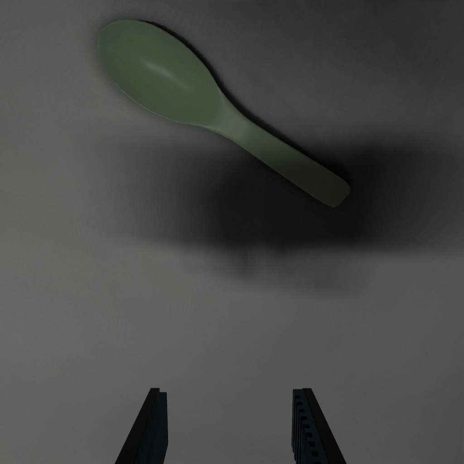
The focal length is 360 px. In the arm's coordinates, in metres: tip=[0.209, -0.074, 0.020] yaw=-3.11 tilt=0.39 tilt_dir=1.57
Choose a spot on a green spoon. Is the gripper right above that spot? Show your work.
Green spoon: pixel (143, 52)
Spot straight below the gripper: (233, 251)
Error right in the picture ≈ -0.044 m
Error up in the picture ≈ 0.119 m
Picture right, in the arm's axes = (cos(yaw), sin(yaw)) = (cos(-3.11), sin(-3.11)) = (-1.000, -0.032)
Picture up, in the arm's axes = (-sin(yaw), cos(yaw)) = (0.032, -1.000)
Move = error right · picture right + error up · picture up = -0.044 · (-1.000, -0.032) + 0.119 · (0.032, -1.000) = (0.048, -0.118) m
Target = tip + move = (0.209, -0.074) + (0.048, -0.118) = (0.257, -0.192) m
Length of the move = √(0.048² + (-0.118)²) = 0.127 m
Lined up (within 0.02 m)? 0.127 ≥ 0.02, so no
